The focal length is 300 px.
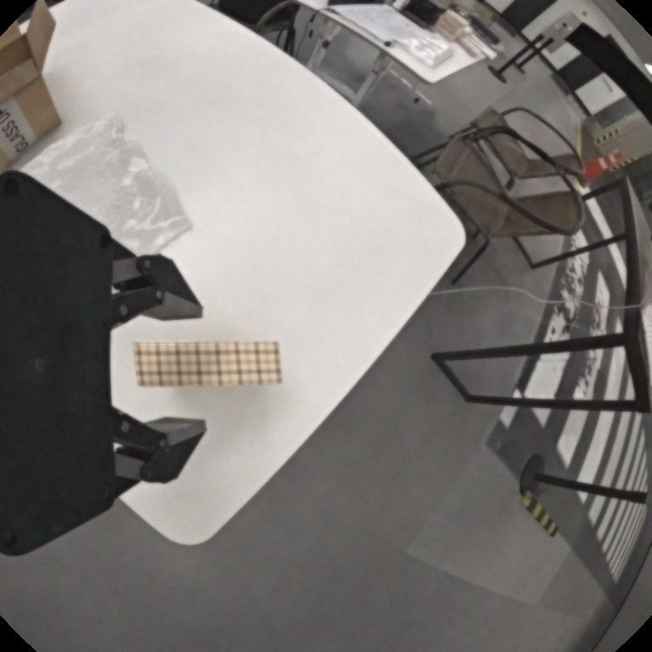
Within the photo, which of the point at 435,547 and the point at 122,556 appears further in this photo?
the point at 435,547

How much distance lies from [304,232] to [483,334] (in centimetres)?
144.9

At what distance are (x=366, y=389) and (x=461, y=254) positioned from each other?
918 mm

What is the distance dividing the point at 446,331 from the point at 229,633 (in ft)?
6.09

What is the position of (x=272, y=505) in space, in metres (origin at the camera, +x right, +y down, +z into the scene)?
(-0.207, 0.700, 1.015)

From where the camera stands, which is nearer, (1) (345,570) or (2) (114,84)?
(2) (114,84)

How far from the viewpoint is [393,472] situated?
3.943 feet

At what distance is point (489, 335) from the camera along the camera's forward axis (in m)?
1.50

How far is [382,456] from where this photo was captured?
1.19m

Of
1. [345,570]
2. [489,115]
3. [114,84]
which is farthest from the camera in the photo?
[489,115]

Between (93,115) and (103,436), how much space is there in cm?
46.9

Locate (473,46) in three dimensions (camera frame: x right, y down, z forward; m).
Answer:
(0.687, -1.304, 0.841)

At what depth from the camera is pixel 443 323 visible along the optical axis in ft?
4.56

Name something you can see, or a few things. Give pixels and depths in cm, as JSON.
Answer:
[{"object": "chair", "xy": [487, 209], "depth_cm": 107.8}, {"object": "bigger plaid box", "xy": [224, 362], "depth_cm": 19.4}]

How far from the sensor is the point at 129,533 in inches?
31.48

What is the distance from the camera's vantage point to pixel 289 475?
1.06 meters

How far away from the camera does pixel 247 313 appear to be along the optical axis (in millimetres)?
307

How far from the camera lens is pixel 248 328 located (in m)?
0.30
